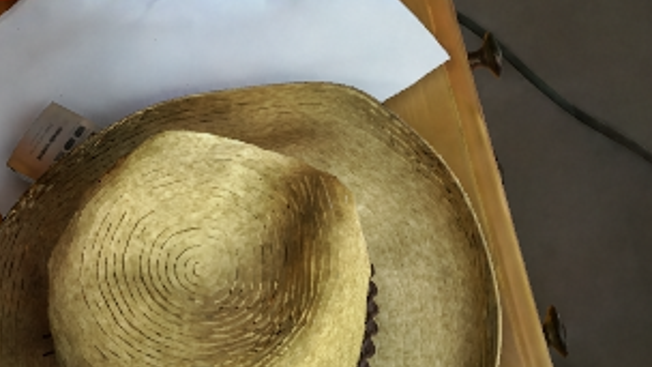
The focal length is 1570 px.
please estimate depth for pixel [329, 275]
It's about 74.5 cm away.
Depth of pixel [61, 28] from the viewer?
The depth is 100.0 cm.
Compare pixel [234, 318] with pixel [372, 187]: which one is closer to the camera?
Pixel [234, 318] is nearer.
Of the straw hat located at [260, 243] and pixel [146, 31], which sits deeper in the scene?
pixel [146, 31]
